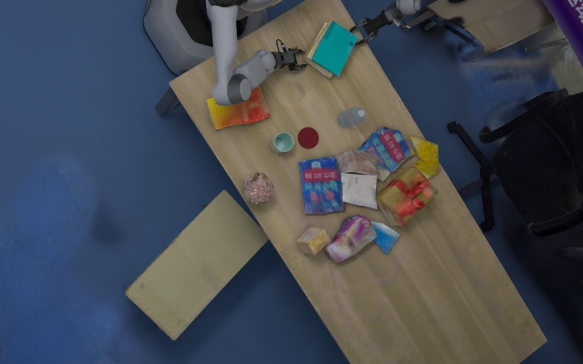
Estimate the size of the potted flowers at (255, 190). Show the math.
Physical size ≈ 12.4 cm
Edge pixels: (248, 201), (267, 175)
Size in the image = √((267 - 248)² + (201 - 175)²) = 32 px
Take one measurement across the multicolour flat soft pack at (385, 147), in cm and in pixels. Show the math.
Physical size ≈ 18.0 cm
Edge pixels: (372, 133), (401, 163)
Size in the image = √((401 - 372)² + (163 - 133)²) = 42 px
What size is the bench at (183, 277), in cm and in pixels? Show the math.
Physical size ≈ 61.9 cm
Edge pixels: (147, 315), (247, 213)
Size in the image = √((247 - 147)² + (315 - 213)²) = 143 px
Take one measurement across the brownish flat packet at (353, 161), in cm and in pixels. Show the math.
Physical size ≈ 22.8 cm
Edge pixels: (335, 157), (385, 168)
Size in the image = √((385 - 335)² + (168 - 157)²) = 51 px
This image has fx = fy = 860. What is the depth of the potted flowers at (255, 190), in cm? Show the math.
Distance = focal length × physical size / size in the image = 860 × 12.4 / 32 = 333.2 cm
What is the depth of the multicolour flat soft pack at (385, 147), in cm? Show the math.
Distance = focal length × physical size / size in the image = 860 × 18.0 / 42 = 368.6 cm
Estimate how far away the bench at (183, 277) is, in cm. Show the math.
Distance = focal length × physical size / size in the image = 860 × 61.9 / 143 = 372.3 cm
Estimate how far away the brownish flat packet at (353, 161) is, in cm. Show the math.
Distance = focal length × physical size / size in the image = 860 × 22.8 / 51 = 384.5 cm
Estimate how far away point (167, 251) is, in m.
3.72
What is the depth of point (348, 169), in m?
3.64
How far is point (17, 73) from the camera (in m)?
4.03
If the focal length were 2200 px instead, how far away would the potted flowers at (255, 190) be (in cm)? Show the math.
Distance = focal length × physical size / size in the image = 2200 × 12.4 / 32 = 852.5 cm
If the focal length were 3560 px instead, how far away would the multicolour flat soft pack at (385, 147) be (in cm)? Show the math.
Distance = focal length × physical size / size in the image = 3560 × 18.0 / 42 = 1525.7 cm
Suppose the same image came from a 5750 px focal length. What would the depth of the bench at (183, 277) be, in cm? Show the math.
Distance = focal length × physical size / size in the image = 5750 × 61.9 / 143 = 2489.0 cm
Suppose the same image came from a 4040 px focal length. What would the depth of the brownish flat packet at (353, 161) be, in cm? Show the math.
Distance = focal length × physical size / size in the image = 4040 × 22.8 / 51 = 1806.1 cm
